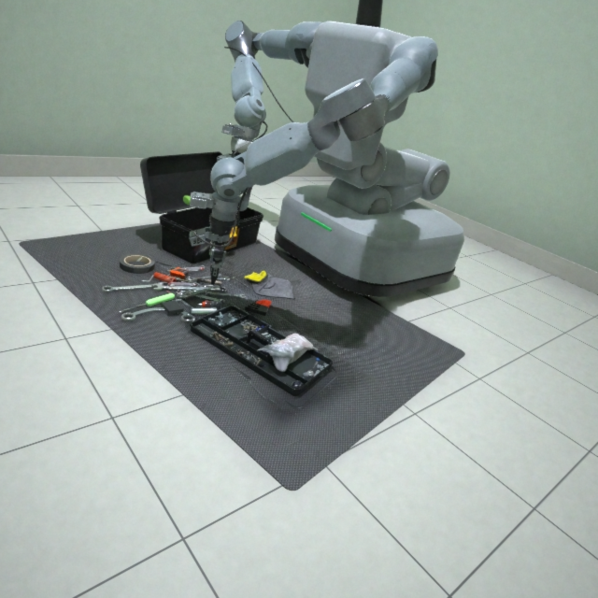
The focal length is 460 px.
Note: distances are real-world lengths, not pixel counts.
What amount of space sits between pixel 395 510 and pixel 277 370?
424 mm

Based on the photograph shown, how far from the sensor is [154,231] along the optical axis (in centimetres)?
175.9

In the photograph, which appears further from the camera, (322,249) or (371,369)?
(322,249)

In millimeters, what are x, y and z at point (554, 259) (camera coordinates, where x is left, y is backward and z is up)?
(-1222, -2199, 190)

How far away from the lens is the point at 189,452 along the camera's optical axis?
0.865 meters

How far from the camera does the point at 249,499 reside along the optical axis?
31.52 inches

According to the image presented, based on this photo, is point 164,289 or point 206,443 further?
point 164,289

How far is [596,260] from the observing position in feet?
6.805

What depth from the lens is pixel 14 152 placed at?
1.971 metres

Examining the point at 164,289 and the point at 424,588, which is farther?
the point at 164,289

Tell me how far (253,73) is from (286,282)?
2.346 ft

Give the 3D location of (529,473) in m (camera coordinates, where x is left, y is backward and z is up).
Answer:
(-0.495, -0.989, -0.375)

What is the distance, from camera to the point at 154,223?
1825 mm

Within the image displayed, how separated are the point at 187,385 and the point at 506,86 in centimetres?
214.1

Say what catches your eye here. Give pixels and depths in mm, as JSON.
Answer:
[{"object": "black parts tray", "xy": [307, 374], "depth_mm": 1131}, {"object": "black tape roll", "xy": [135, 269], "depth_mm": 1426}, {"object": "plastic bag", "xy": [285, 351], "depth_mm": 1109}]

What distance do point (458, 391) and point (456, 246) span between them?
651mm

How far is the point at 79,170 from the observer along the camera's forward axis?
2160 millimetres

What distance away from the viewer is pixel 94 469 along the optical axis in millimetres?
795
